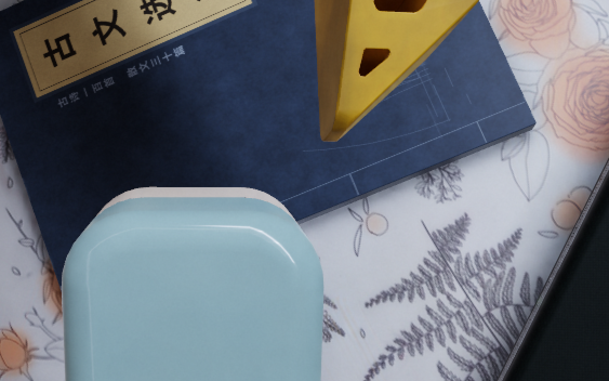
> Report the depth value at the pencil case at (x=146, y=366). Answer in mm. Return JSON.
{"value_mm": 132}
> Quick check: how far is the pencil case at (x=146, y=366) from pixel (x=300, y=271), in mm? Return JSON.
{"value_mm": 28}
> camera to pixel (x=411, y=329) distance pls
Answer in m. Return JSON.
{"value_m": 0.316}
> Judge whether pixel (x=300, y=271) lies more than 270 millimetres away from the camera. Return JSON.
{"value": false}
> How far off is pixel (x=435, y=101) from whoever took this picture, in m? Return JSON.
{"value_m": 0.327}
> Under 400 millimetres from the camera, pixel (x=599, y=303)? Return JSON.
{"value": true}
